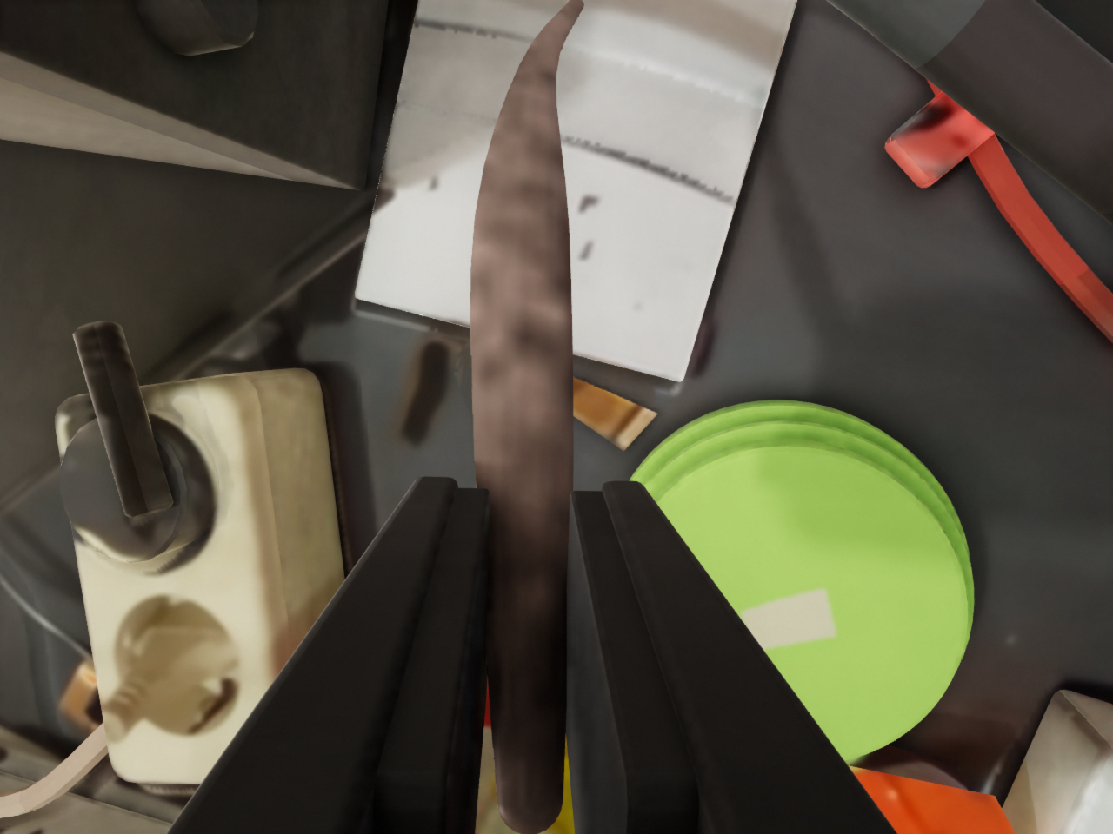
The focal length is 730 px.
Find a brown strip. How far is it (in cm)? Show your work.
Location: (623, 422)
Opposite edges: (598, 433), (615, 394)
Apparent size = √((615 − 598)² + (433 − 394)²) = 43 px
True size ≈ 1.1 cm
Depth = focal length × true size / apparent size = 730 × 1.1 / 43 = 18.7 cm
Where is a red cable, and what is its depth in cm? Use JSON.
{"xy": [930, 127], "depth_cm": 15.5}
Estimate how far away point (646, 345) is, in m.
0.176
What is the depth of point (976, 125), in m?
0.153
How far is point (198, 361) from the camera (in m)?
0.213
